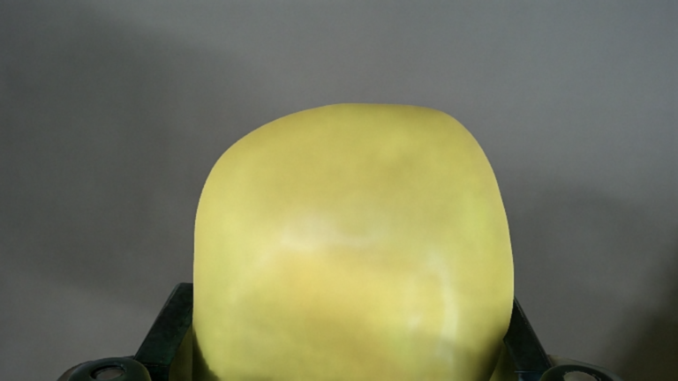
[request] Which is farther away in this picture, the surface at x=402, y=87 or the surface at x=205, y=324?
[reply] the surface at x=402, y=87
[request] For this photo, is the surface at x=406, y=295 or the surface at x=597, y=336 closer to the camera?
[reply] the surface at x=406, y=295
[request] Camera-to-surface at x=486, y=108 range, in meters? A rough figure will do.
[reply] 0.25 meters
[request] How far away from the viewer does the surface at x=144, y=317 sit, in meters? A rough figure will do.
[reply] 0.26 meters
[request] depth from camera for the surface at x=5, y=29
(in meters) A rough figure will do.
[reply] 0.24 meters
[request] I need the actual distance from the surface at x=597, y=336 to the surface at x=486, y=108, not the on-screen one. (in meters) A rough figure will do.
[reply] 0.09 meters
